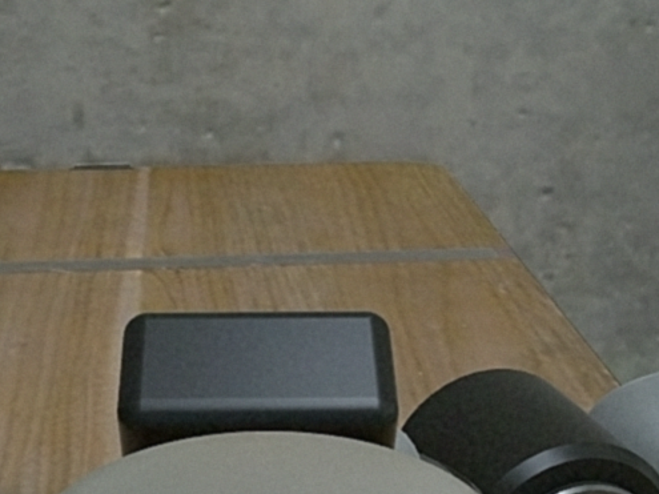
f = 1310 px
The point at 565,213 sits 99.8 centimetres from the camera.
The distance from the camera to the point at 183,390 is 19.2 centimetres.
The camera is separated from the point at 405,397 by 57.0 centimetres.
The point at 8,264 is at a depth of 73.3 centimetres.
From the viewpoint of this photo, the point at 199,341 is 19.9 centimetres away.
